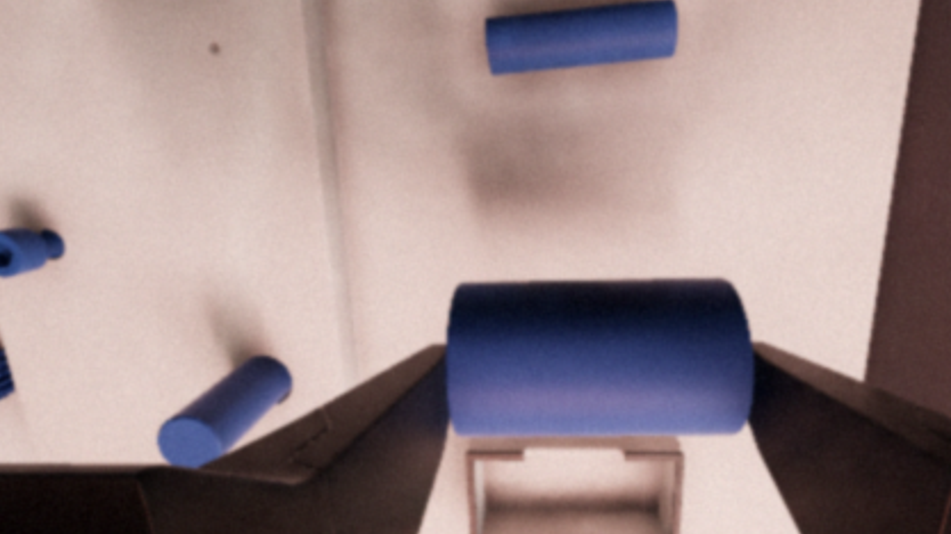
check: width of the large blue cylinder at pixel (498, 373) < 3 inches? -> Yes
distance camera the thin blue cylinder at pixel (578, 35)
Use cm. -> About 13.5 centimeters.
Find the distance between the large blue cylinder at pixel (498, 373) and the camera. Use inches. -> It's roughly 3.9 inches from the lens.
